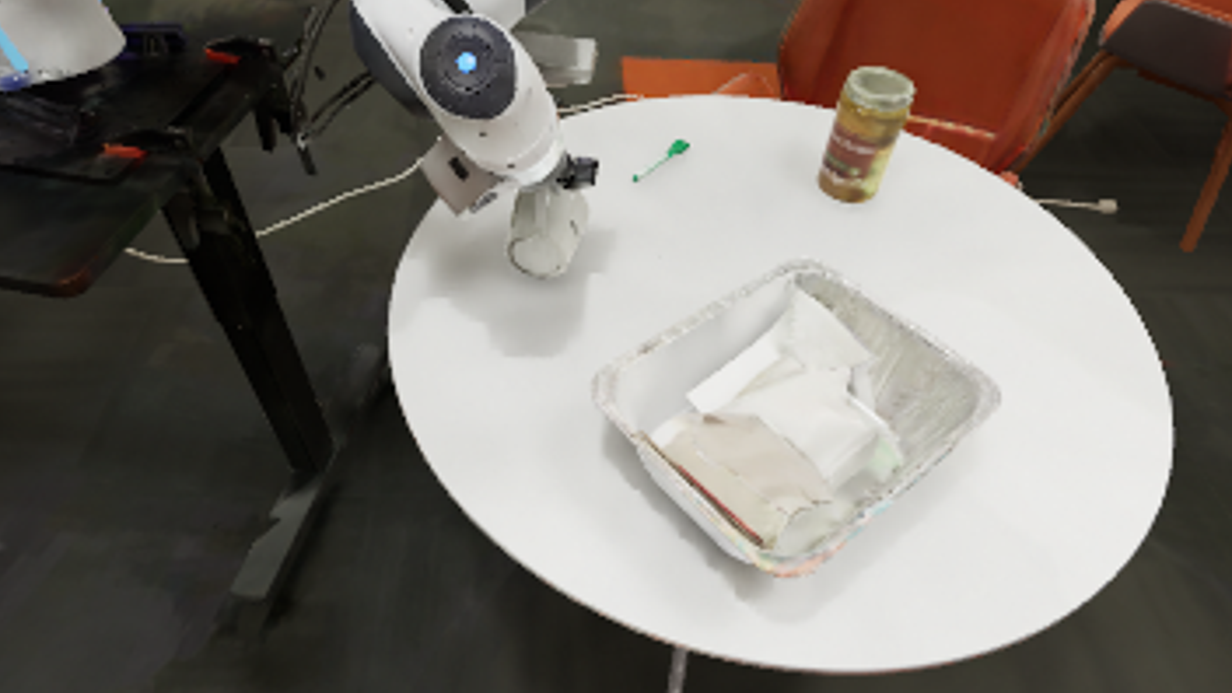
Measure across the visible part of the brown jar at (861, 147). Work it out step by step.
True size ≈ 13.0 cm
Opposite edges: (845, 202), (873, 109)
Size in the image = √((873 − 845)² + (202 − 109)²) = 97 px
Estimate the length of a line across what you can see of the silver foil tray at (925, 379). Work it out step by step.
True size ≈ 25.9 cm
Opposite edges: (711, 301), (889, 503)
Size in the image = √((889 − 711)² + (503 − 301)²) = 269 px
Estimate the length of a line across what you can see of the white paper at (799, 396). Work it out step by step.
True size ≈ 16.9 cm
Opposite edges: (749, 346), (867, 464)
Size in the image = √((867 − 749)² + (464 − 346)²) = 167 px
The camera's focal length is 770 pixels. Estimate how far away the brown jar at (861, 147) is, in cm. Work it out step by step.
Distance = focal length × true size ÷ size in the image = 770 × 13.0 ÷ 97 = 103.2 cm
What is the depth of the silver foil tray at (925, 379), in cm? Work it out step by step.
Distance = focal length × true size ÷ size in the image = 770 × 25.9 ÷ 269 = 74.1 cm
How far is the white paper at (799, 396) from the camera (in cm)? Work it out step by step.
Distance = focal length × true size ÷ size in the image = 770 × 16.9 ÷ 167 = 77.9 cm
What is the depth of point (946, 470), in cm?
77.9
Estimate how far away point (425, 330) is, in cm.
86.9
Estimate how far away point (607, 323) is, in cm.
89.0
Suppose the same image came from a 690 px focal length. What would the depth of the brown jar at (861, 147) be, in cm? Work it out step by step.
Distance = focal length × true size ÷ size in the image = 690 × 13.0 ÷ 97 = 92.5 cm
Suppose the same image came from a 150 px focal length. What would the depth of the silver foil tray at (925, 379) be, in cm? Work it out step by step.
Distance = focal length × true size ÷ size in the image = 150 × 25.9 ÷ 269 = 14.4 cm
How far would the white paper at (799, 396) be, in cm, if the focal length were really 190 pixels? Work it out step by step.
Distance = focal length × true size ÷ size in the image = 190 × 16.9 ÷ 167 = 19.2 cm
